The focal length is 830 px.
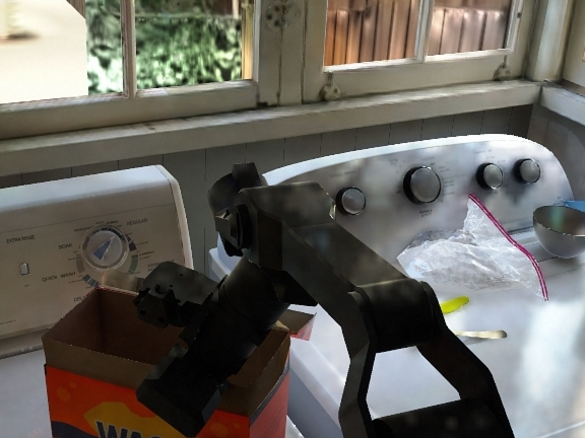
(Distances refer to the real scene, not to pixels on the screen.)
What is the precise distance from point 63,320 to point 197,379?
0.735 feet

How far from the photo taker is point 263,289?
0.672m

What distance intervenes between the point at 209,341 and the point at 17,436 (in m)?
0.444

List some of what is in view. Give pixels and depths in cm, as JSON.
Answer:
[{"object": "plastic zip bag", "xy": [477, 251], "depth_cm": 142.6}, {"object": "washer dial", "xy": [104, 246], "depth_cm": 123.5}, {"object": "control knob", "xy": [420, 180], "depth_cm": 147.8}, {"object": "metal bowl", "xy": [573, 227], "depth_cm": 155.1}]

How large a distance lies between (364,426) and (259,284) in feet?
0.826

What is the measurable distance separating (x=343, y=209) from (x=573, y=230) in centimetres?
46.1

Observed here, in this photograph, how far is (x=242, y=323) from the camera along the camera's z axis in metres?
0.695

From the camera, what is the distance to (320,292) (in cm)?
53.5

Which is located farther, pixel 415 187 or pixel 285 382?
pixel 415 187

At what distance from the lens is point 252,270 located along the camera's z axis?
673 mm

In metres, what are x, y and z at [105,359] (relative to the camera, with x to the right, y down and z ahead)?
(-0.180, 0.135, 0.804)

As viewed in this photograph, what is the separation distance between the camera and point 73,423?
0.858 metres

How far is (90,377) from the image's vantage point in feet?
2.699

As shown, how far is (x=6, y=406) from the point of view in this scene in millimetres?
1080

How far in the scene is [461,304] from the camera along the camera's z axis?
4.423 feet

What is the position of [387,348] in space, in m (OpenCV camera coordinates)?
(0.054, 0.074, 0.473)

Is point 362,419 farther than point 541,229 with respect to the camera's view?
No
